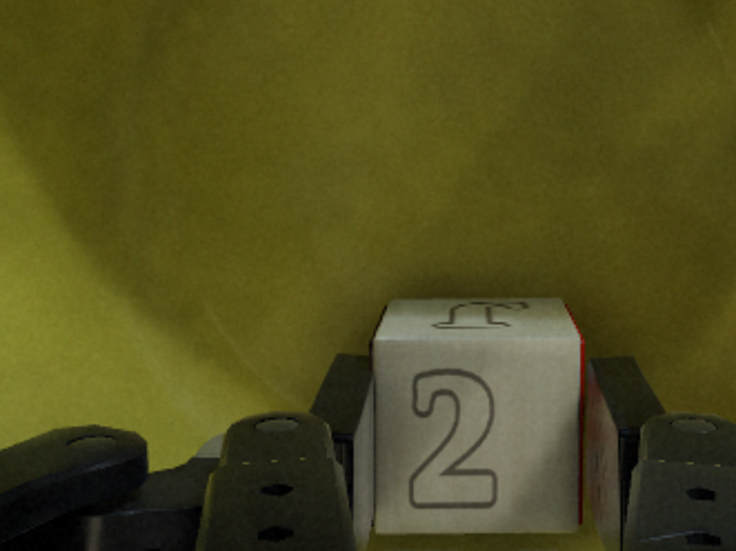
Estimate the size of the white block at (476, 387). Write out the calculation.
Actual span ≈ 3.8 cm
Endpoints: (476, 298), (476, 533)
Span in pixels = 533 - 298 = 235 px
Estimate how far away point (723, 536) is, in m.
0.08
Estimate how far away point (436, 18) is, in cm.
17.5
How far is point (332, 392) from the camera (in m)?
0.14
